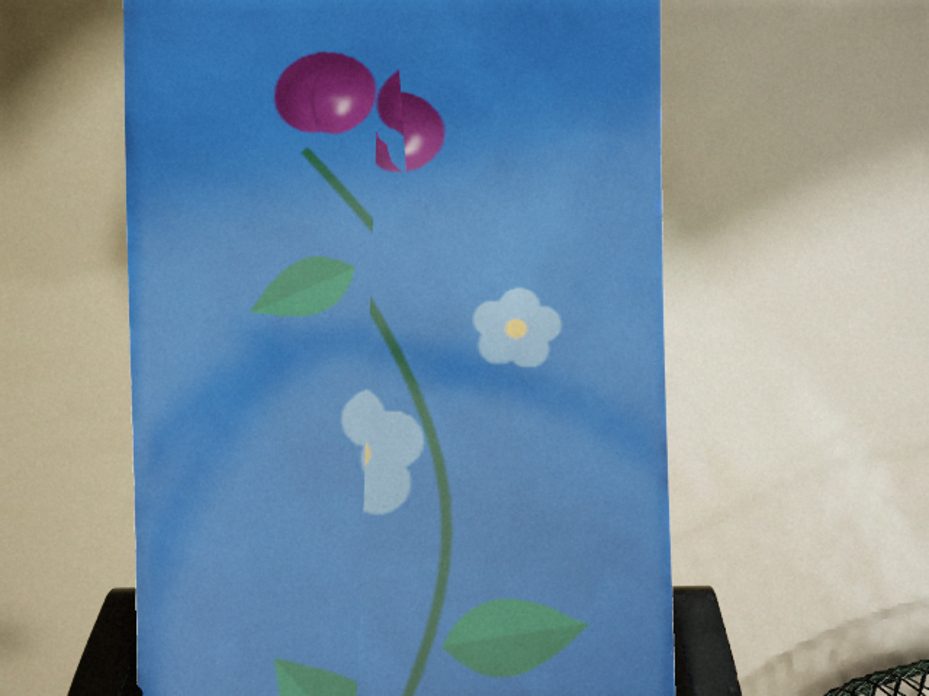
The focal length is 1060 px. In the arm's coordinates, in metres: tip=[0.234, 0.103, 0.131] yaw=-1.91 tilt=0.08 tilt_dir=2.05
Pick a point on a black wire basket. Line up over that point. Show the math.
Black wire basket: at (876, 683)
Spot straight below the gripper: (443, 397)
Offset right in the image ≈ 0.151 m
Offset up in the image ≈ -0.242 m
Image right, in the arm's axes = (cos(yaw), sin(yaw)) = (cos(-1.91), sin(-1.91)) = (-0.333, -0.943)
Image up, in the arm's axes = (-sin(yaw), cos(yaw)) = (0.943, -0.333)
Move = offset right × image right + offset up × image up = 0.151 × (-0.333, -0.943) + (-0.242) × (0.943, -0.333) = (-0.278, -0.062) m
New position = tip + move = (0.234, 0.103) + (-0.278, -0.062) = (-0.044, 0.041) m
Length of the move = √((-0.278)² + (-0.062)²) = 0.285 m
Lined up before moving (within 0.02 m)? 0.285 ≥ 0.02, so no
